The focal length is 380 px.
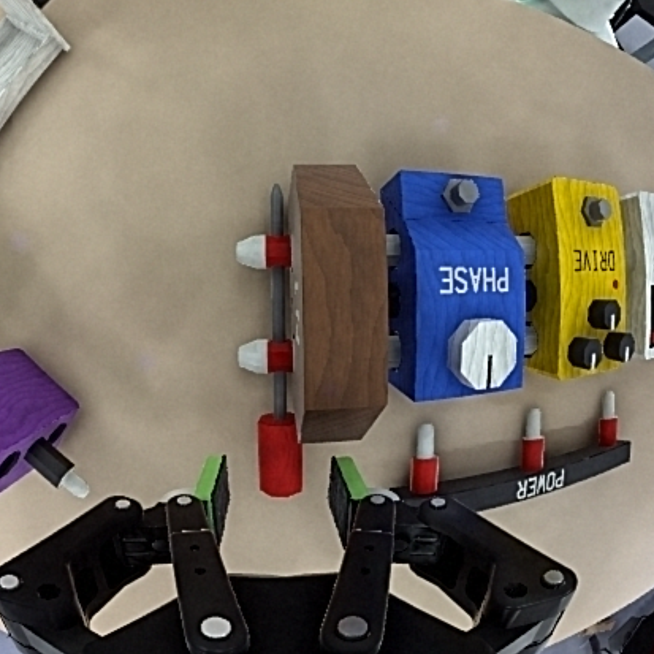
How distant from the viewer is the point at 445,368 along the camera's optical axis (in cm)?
14.8

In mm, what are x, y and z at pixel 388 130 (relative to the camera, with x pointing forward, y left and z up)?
(190, -37, 108)

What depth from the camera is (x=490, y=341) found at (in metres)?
0.137

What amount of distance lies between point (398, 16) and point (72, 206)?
0.237 meters

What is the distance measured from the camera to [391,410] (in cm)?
20.4

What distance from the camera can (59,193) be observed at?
0.550 feet

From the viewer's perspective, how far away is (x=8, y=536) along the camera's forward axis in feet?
0.595

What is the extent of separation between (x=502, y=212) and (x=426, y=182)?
0.041 meters

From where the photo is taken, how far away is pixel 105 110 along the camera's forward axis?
166 mm

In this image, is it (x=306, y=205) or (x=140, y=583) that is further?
(x=140, y=583)

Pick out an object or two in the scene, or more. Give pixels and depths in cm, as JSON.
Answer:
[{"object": "power bar", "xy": [600, 453], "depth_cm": 20.5}, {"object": "yellow pedal", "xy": [580, 212], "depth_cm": 15.3}, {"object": "blue pedal", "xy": [485, 296], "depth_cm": 14.8}]

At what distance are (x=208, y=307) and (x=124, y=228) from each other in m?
0.064

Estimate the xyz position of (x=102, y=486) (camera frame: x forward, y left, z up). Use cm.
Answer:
(18.7, 13.1, -10.3)

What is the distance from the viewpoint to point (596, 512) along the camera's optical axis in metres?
0.241

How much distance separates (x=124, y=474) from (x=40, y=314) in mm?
106

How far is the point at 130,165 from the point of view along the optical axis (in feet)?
0.566

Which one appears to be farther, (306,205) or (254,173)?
(254,173)
